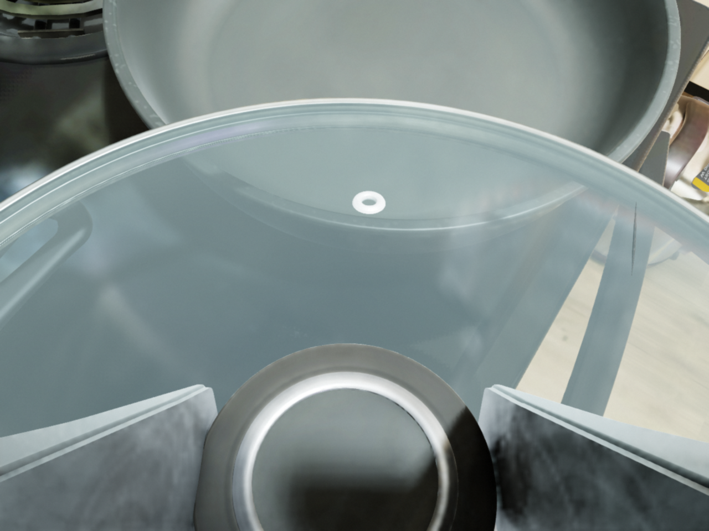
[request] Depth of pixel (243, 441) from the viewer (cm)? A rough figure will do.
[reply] 10 centimeters
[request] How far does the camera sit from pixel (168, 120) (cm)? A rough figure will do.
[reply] 30 centimeters
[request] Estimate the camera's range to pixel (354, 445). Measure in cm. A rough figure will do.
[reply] 10 centimeters
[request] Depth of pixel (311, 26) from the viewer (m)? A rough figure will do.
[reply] 0.36 meters
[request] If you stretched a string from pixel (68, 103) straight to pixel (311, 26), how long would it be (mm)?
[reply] 144 millimeters
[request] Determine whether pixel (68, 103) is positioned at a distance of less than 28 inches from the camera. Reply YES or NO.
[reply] YES
